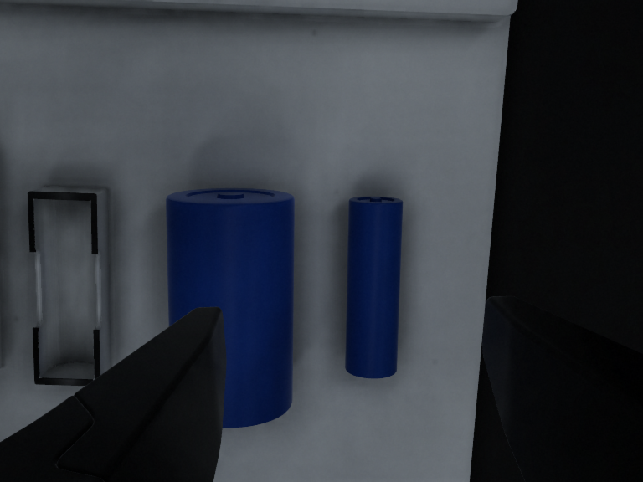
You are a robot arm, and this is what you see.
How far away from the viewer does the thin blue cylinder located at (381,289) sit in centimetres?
19.2cm
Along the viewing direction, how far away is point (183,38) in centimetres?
19.3cm
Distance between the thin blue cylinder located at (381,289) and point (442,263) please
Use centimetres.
2.5cm
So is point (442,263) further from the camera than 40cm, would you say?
No
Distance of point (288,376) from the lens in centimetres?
18.8cm
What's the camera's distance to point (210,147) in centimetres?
19.9cm
